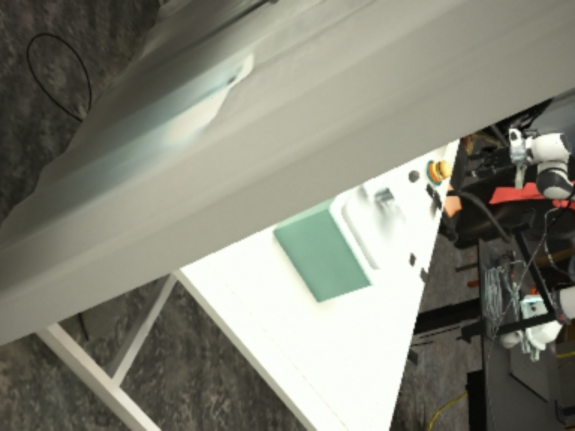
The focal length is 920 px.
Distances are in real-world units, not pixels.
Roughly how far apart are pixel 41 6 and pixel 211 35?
2.574 ft

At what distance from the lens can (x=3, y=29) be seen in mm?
2911

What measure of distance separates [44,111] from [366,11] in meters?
1.44

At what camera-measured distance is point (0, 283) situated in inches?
84.46

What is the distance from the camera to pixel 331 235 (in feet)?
7.56

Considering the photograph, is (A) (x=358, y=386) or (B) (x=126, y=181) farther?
(A) (x=358, y=386)

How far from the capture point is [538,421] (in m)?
3.45

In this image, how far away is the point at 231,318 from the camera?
2134mm

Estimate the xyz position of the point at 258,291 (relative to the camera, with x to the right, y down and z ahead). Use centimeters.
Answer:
(-7.1, 18.5, 224.7)

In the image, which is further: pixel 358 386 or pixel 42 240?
pixel 358 386

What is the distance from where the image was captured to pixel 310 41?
1.96 meters

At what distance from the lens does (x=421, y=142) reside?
128.8cm

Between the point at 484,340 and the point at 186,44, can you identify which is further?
the point at 484,340

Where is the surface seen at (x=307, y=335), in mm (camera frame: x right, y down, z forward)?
(52, 309, 2358)

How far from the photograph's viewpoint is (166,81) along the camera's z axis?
2613 mm

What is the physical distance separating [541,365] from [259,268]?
174.3 cm

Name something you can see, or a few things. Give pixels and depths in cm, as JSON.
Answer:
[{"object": "red cloth", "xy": [502, 192], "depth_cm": 420.3}]

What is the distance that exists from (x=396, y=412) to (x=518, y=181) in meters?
1.42
